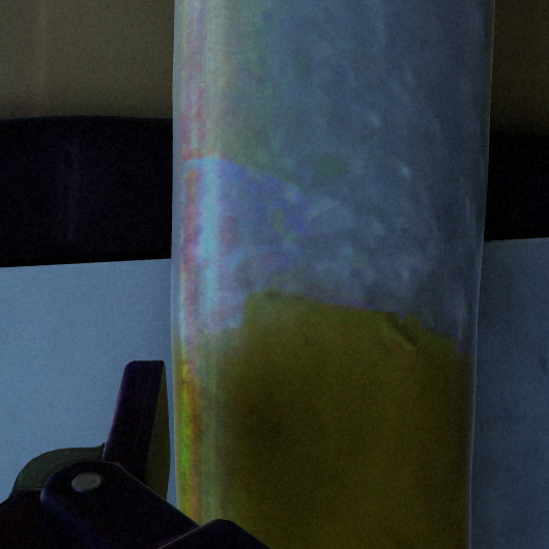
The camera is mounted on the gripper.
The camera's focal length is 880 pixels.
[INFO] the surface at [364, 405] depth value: 17.3 cm
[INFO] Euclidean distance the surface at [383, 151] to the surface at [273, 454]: 6.4 cm
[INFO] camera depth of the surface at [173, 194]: 18.6 cm
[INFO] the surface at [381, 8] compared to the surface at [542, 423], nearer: the surface at [381, 8]
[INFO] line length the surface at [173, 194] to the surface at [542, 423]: 11.9 cm
